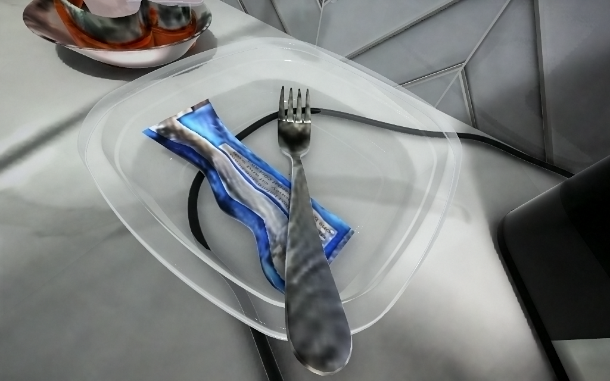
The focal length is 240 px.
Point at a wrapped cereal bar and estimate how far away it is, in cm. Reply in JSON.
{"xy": [266, 197], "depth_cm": 13.2}
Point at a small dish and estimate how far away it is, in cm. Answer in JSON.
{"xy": [55, 30], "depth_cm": 18.6}
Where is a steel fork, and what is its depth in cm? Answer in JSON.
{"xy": [314, 340], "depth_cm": 6.2}
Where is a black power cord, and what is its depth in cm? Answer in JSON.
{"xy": [568, 175], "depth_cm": 19.8}
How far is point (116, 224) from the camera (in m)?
0.126
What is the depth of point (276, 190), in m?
0.137
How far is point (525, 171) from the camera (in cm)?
20.2
